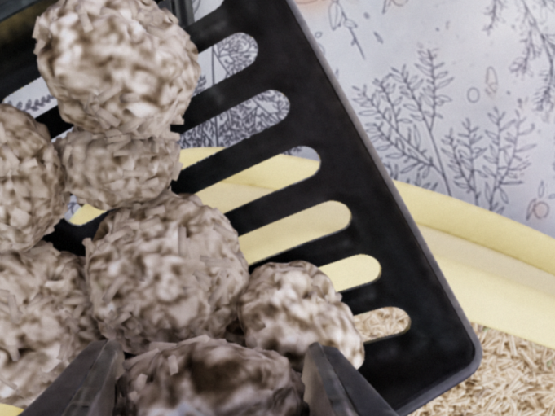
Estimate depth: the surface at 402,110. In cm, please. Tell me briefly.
Roughly 40.3 cm.
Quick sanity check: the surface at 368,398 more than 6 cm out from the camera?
yep
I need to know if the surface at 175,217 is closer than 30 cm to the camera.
yep
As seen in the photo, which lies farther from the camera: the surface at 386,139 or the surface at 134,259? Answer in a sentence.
The surface at 386,139 is the more distant one.
